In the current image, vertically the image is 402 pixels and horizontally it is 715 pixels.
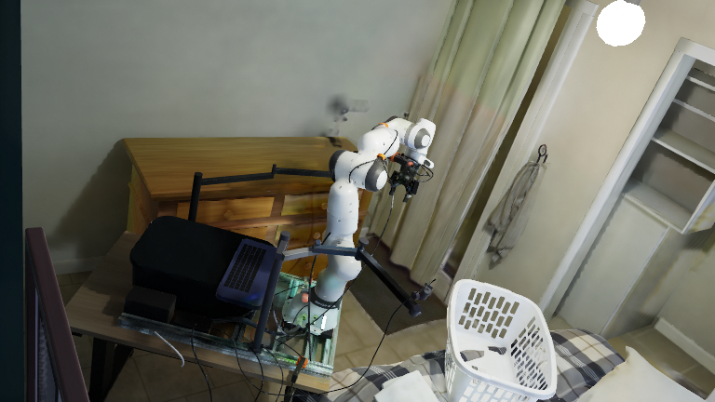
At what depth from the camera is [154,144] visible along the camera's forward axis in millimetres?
2996

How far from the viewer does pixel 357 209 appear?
203.0 cm

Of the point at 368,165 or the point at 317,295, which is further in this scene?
the point at 317,295

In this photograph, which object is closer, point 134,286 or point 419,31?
point 134,286

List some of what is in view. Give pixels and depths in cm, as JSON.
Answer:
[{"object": "chest drawer", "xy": [296, 203], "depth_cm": 315.8}, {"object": "white laundry basket", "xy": [494, 378], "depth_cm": 204.3}]

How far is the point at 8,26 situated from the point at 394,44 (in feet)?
10.309

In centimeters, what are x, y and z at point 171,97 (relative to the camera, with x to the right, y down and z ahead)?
(-96.4, -53.9, 302.8)

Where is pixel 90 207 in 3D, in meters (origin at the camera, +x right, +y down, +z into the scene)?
(-1.431, 0.037, 3.130)

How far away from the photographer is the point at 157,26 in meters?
2.796

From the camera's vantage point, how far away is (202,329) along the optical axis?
2.111 m

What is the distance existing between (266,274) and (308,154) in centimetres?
129.9

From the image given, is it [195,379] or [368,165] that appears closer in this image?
[368,165]

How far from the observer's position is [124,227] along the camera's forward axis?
130.08 inches

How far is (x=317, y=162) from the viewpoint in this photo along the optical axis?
130.69 inches

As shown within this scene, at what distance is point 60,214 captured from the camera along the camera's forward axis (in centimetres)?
305.9

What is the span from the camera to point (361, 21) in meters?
3.382

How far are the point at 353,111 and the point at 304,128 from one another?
0.346 m

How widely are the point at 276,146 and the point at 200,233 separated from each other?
111.1 cm
